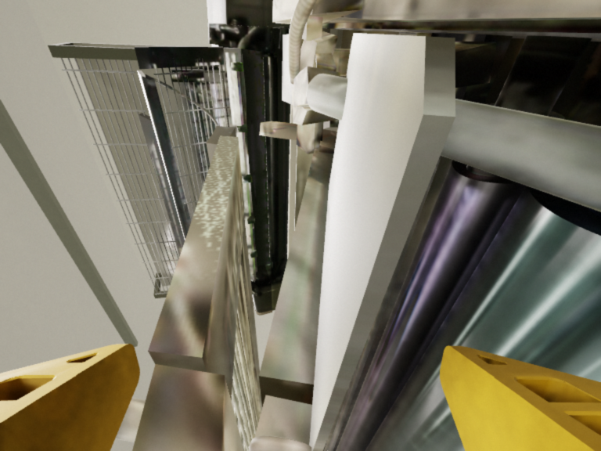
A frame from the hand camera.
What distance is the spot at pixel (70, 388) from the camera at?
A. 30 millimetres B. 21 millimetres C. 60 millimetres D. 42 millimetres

C

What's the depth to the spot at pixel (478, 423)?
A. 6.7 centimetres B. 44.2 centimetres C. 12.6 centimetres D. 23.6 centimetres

A

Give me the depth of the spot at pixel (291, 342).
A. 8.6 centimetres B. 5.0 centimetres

A

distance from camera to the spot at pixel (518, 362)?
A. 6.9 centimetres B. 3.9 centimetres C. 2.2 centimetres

A

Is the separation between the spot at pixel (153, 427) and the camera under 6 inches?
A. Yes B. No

A

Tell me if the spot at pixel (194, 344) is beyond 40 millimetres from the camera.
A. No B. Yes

B

